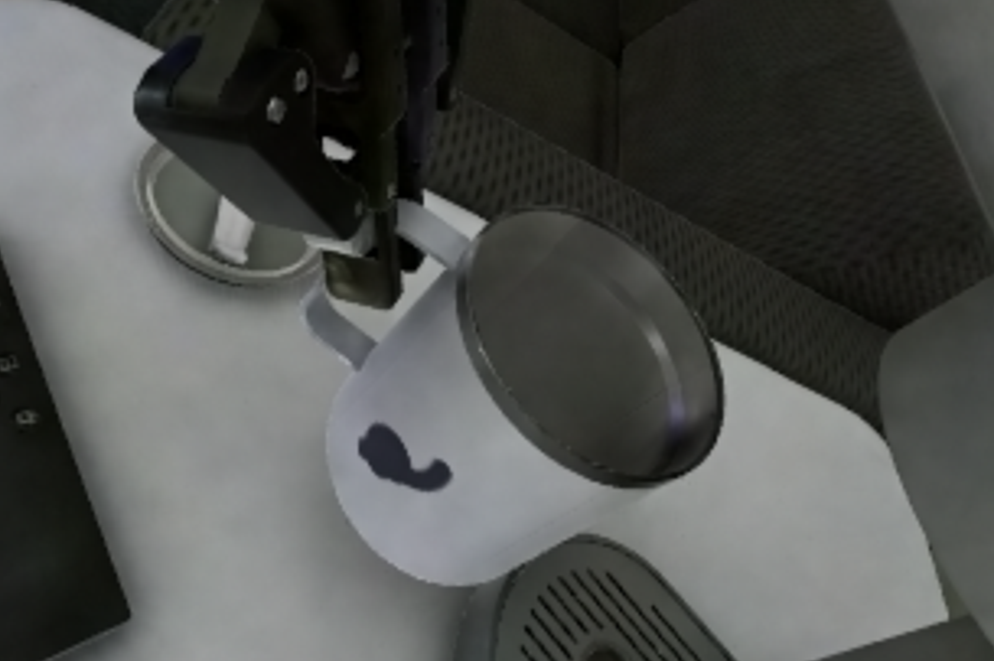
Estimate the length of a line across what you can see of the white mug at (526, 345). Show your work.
True size ~ 12.5 cm
Edges: (326, 455), (665, 270)
Size in pixels = sqrt((665 - 326)**2 + (455 - 270)**2) = 386 px
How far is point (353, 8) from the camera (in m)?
0.181
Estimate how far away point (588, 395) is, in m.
0.293
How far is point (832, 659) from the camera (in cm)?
30.2
